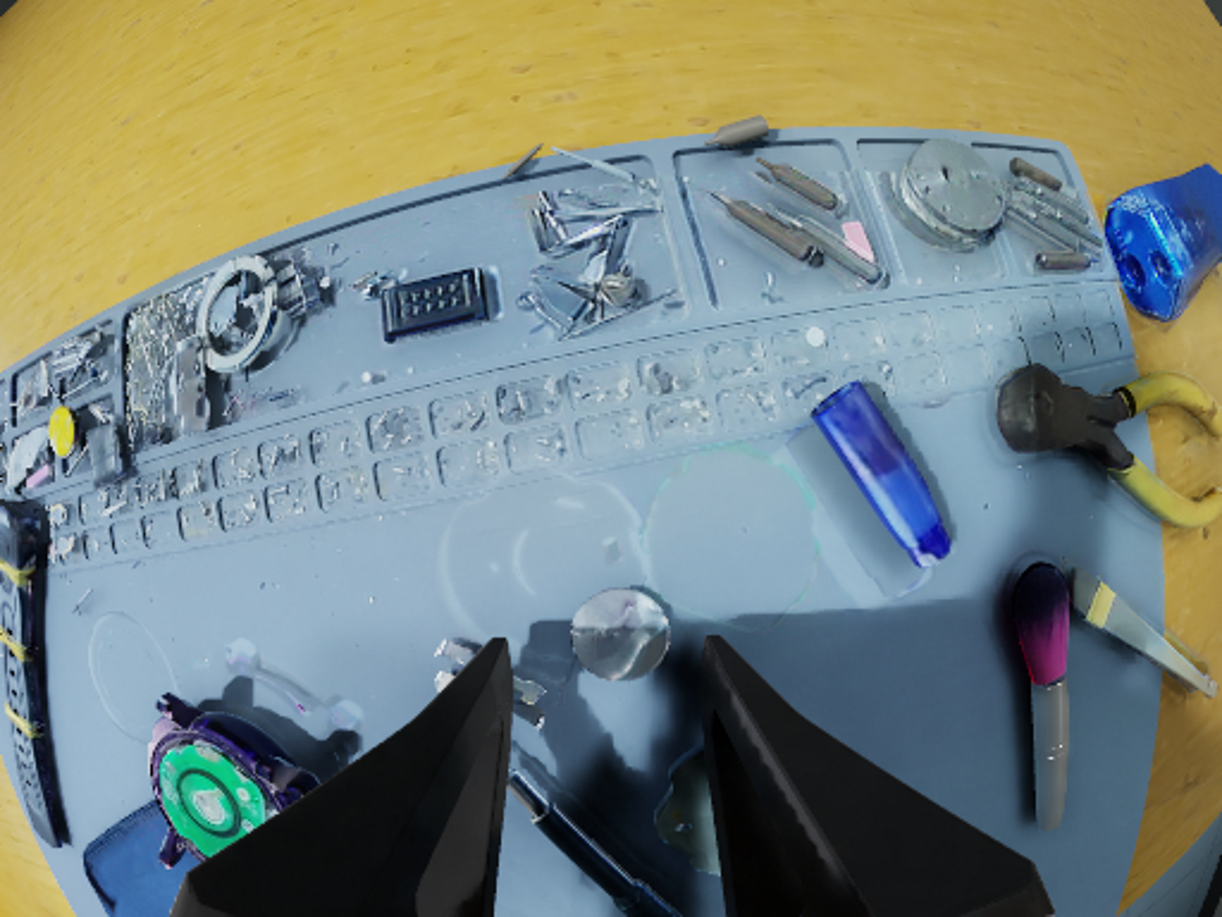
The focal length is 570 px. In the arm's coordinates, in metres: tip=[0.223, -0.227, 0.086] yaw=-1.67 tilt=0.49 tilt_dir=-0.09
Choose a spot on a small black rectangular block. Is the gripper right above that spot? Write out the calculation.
Small black rectangular block: at (406, 311)
Spot straight below the gripper: (606, 655)
Error right in the picture ≈ -0.042 m
Error up in the picture ≈ 0.071 m
Picture right, in the arm's axes = (cos(yaw), sin(yaw)) = (cos(-1.67), sin(-1.67)) = (-0.099, -0.995)
Picture up, in the arm's axes = (-sin(yaw), cos(yaw)) = (0.995, -0.099)
Move = error right * picture right + error up * picture up = -0.042 * (-0.099, -0.995) + 0.071 * (0.995, -0.099) = (0.075, 0.035) m
Target = tip + move = (0.223, -0.227) + (0.075, 0.035) = (0.298, -0.192) m
Length of the move = sqrt(0.075^2 + 0.035^2) = 0.083 m
Lined up (within 0.02 m)? 0.083 >= 0.02, so no
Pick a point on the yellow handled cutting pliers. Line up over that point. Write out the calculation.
Yellow handled cutting pliers: at (1025, 421)
Spot straight below the gripper: (606, 655)
Error right in the picture ≈ 0.097 m
Error up in the picture ≈ 0.048 m
Picture right, in the arm's axes = (cos(yaw), sin(yaw)) = (cos(-1.67), sin(-1.67)) = (-0.099, -0.995)
Picture up, in the arm's axes = (-sin(yaw), cos(yaw)) = (0.995, -0.099)
Move = error right * picture right + error up * picture up = 0.097 * (-0.099, -0.995) + 0.048 * (0.995, -0.099) = (0.038, -0.101) m
Target = tip + move = (0.223, -0.227) + (0.038, -0.101) = (0.261, -0.328) m
Length of the move = sqrt(0.038^2 + (-0.101)^2) = 0.108 m
Already lined up (within 0.02 m)? 0.108 >= 0.02, so no
